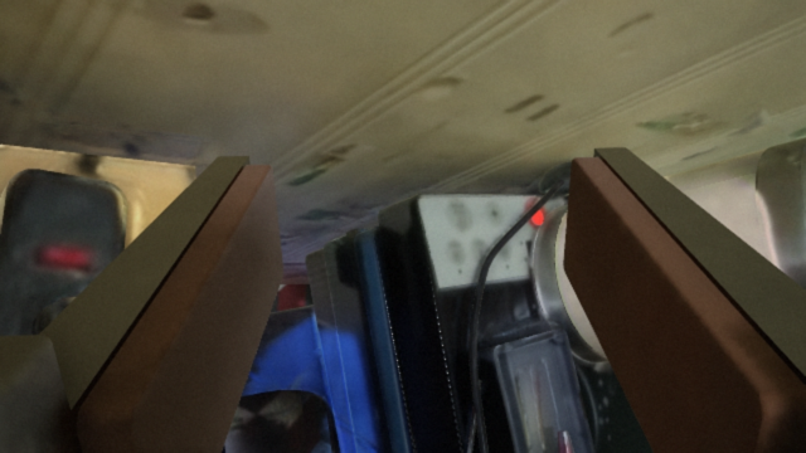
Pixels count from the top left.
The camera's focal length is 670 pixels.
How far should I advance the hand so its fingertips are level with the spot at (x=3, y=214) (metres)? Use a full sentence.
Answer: Along the tool axis, the spot at (x=3, y=214) sits beyond the tool tip by 0.206 metres.
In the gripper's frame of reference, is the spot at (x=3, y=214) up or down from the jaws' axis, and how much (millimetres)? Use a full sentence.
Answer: In the gripper's own frame, the vertical correction needed to align with the spot at (x=3, y=214) is 84 millimetres down.
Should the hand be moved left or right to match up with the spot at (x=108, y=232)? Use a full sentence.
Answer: The lateral correction needed for the spot at (x=108, y=232) is to the left.
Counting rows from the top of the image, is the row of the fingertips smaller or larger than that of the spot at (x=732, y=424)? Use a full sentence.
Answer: The row number is smaller for the fingertips.
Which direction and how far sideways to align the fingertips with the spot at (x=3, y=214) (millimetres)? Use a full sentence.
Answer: I need to move sideways to line up with the spot at (x=3, y=214), and the move is 184 millimetres to the left.
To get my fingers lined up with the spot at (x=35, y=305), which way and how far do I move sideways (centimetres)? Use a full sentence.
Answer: The lateral move that lines the hand up with the spot at (x=35, y=305) is 16.8 centimetres to the left.
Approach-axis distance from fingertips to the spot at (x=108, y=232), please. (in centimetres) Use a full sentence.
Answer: The gripper's remaining advance to be level with the spot at (x=108, y=232) is 22.5 centimetres.
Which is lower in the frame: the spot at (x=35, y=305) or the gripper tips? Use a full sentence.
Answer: In the frame, the spot at (x=35, y=305) appears lower than the gripper tips.
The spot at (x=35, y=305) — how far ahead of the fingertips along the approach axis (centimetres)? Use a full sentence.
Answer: Along the tool axis, the spot at (x=35, y=305) sits beyond the tool tip by 18.6 centimetres.
